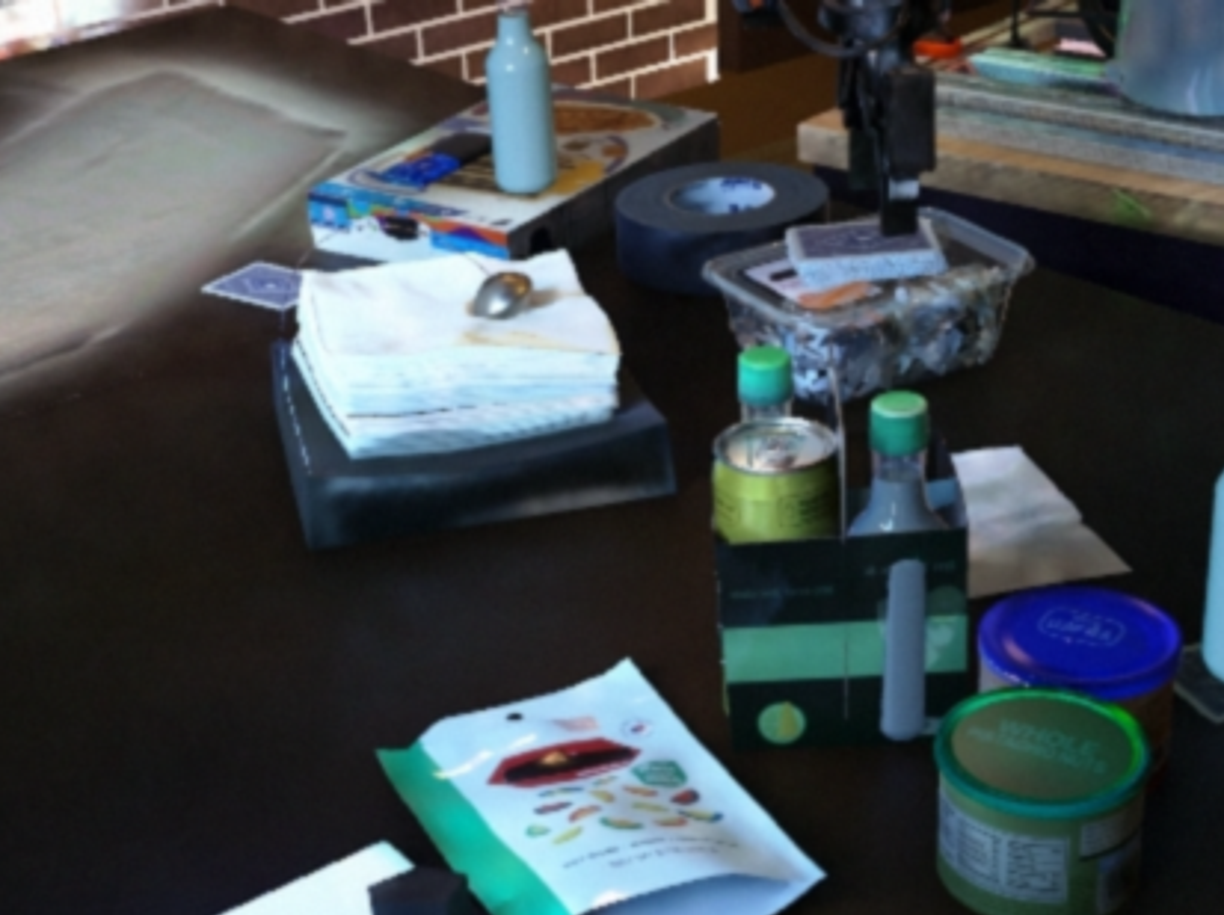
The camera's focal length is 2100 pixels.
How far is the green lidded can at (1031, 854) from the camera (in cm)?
84.2
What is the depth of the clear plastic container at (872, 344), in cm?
130.7
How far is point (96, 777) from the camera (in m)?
1.02
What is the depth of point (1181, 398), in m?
1.28
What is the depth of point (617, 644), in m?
1.09
